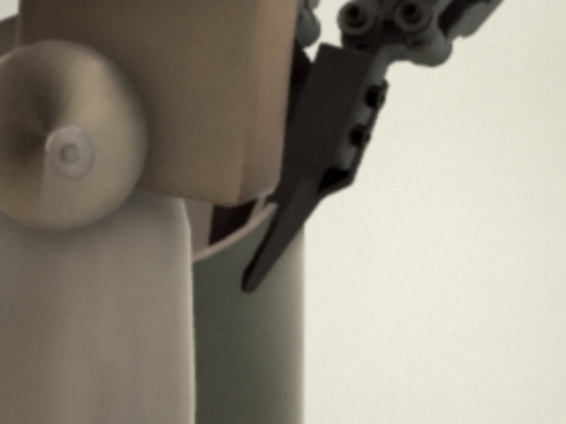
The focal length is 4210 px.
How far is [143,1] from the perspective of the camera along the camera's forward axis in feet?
2.760

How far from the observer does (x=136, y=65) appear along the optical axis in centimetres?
84.4

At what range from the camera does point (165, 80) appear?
0.842m

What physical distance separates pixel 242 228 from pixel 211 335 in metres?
0.029

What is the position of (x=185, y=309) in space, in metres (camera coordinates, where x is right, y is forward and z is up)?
(-0.020, 0.866, -0.020)

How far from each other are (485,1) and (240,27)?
0.172m

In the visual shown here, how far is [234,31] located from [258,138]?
0.023m

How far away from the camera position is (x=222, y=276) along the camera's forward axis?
0.969 metres

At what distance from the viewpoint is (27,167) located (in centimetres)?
84.7

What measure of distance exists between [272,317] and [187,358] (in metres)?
0.129

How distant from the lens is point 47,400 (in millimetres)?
856

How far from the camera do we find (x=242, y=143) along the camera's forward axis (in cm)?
83.9

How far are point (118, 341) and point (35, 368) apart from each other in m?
0.018

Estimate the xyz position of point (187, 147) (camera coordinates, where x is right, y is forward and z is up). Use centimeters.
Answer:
(-1.9, 84.2, 1.3)

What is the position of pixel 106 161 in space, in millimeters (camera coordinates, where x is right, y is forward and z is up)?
(-35, 840, 10)

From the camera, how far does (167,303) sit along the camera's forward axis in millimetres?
857

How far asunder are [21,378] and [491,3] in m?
0.193

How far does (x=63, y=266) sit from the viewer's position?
0.851 meters
